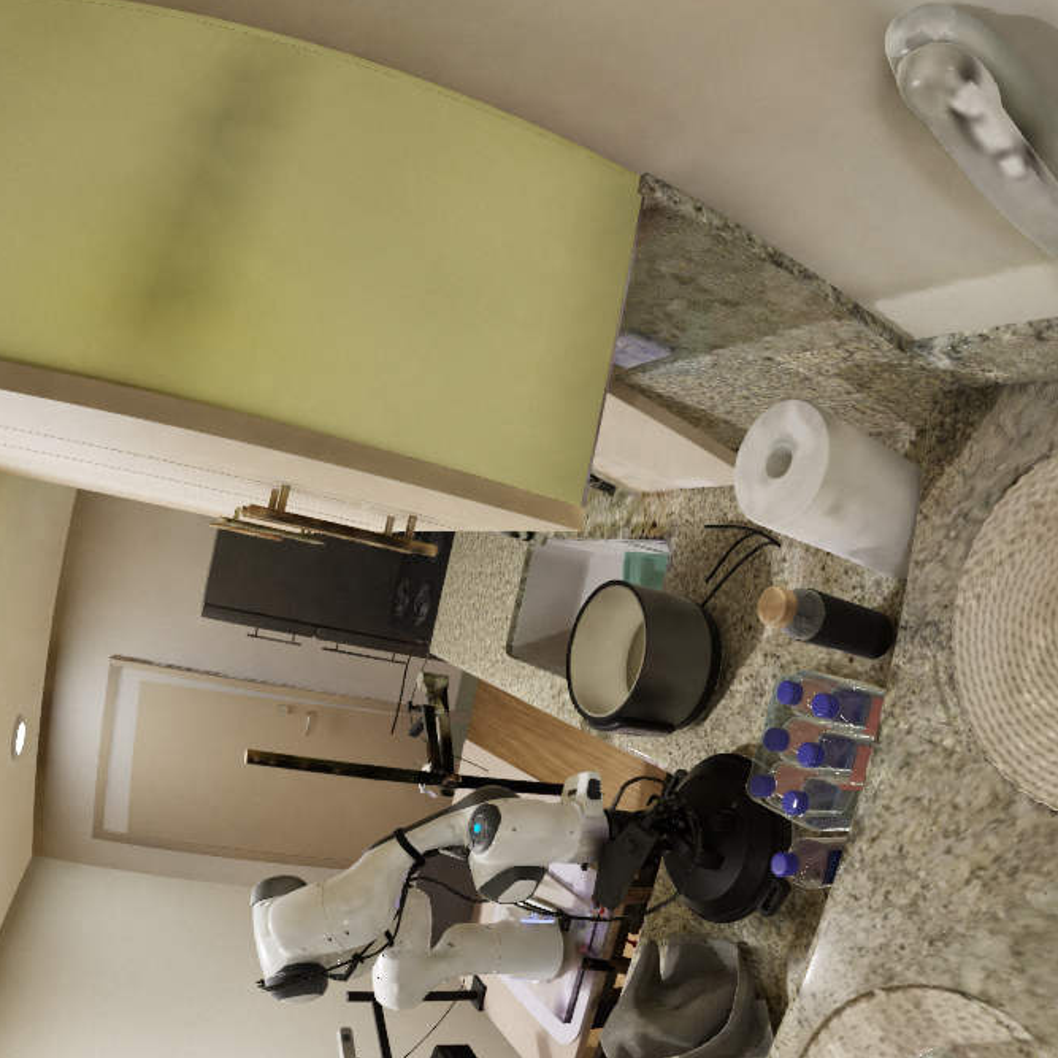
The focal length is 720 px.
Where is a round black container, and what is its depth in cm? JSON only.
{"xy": [686, 678], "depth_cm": 117.0}
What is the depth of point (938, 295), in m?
0.576
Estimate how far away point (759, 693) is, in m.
1.120
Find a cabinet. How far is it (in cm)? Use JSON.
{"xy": [189, 432], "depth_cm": 43.7}
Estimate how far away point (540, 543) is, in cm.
160.6
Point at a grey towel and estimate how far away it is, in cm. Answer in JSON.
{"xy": [711, 1003], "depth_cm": 93.9}
